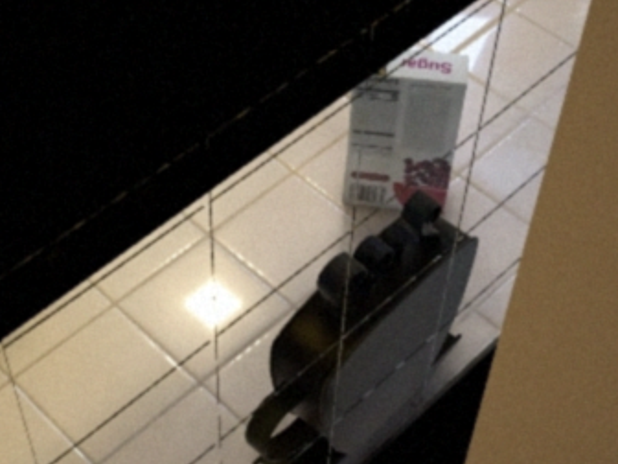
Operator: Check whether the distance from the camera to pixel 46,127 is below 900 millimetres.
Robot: yes
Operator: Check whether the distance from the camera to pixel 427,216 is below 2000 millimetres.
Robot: yes
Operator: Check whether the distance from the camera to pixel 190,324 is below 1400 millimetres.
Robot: yes
